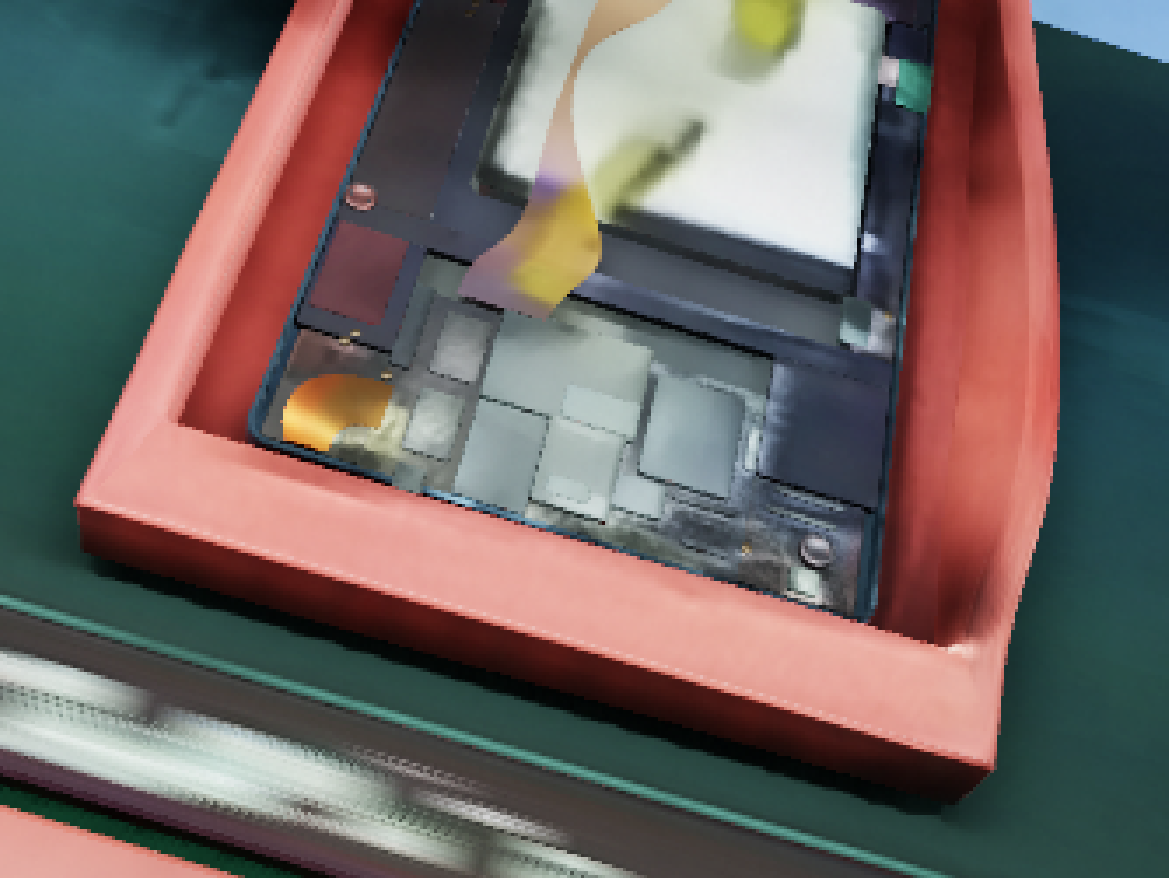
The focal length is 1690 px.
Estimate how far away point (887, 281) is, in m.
0.502
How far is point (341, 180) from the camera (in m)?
0.494
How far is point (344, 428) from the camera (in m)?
0.436
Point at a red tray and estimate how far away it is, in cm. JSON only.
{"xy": [659, 645], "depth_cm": 40.6}
